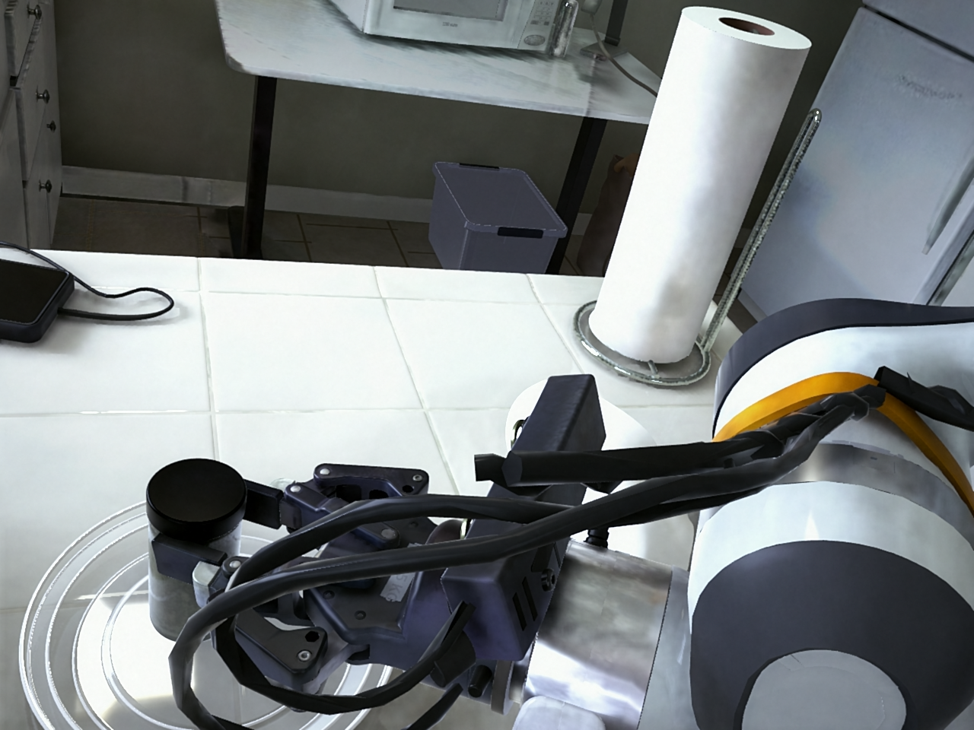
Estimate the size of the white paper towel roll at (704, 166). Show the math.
Real span ~ 28.8 cm
Endpoints: (645, 361), (750, 15)
Apparent span = sqrt((750 - 645)**2 + (361 - 15)**2) = 362 px
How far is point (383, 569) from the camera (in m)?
0.163
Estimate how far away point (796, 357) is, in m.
0.340
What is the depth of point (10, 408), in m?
0.554
